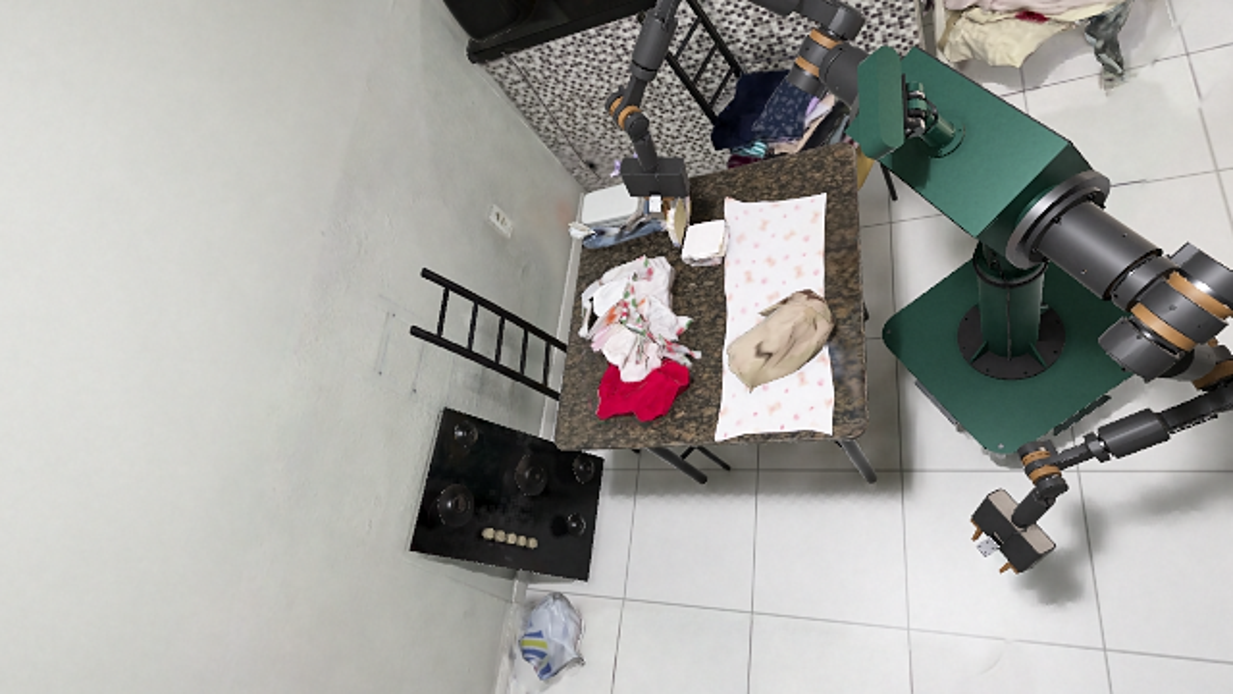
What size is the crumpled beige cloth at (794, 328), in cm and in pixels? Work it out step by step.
Real size ≈ 25.0 cm
Edge pixels: (735, 373), (827, 304)
Size in the image = √((827 − 735)² + (373 − 304)²) = 115 px
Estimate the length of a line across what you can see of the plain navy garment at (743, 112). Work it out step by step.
Real size ≈ 25.0 cm
Edge pixels: (723, 150), (765, 71)
Size in the image = √((765 − 723)² + (150 − 71)²) = 89 px
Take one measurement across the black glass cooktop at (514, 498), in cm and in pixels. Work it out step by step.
Real size ≈ 44.5 cm
Edge pixels: (498, 566), (530, 434)
Size in the image = √((530 − 498)² + (566 − 434)²) = 136 px
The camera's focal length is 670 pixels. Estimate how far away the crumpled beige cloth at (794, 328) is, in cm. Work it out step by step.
Depth = focal length × real size ÷ size in the image = 670 × 25.0 ÷ 115 = 145.7 cm
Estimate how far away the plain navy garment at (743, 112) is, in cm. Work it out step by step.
Depth = focal length × real size ÷ size in the image = 670 × 25.0 ÷ 89 = 188.2 cm
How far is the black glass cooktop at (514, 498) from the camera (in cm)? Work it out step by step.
Depth = focal length × real size ÷ size in the image = 670 × 44.5 ÷ 136 = 219.2 cm
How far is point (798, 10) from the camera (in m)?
1.282
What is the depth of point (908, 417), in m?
2.083
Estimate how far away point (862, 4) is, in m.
2.008
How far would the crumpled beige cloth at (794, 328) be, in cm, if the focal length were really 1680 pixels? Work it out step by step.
Depth = focal length × real size ÷ size in the image = 1680 × 25.0 ÷ 115 = 365.2 cm
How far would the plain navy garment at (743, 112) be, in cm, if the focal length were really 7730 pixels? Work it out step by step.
Depth = focal length × real size ÷ size in the image = 7730 × 25.0 ÷ 89 = 2171.3 cm
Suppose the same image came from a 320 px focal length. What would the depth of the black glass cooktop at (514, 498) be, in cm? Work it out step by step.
Depth = focal length × real size ÷ size in the image = 320 × 44.5 ÷ 136 = 104.7 cm
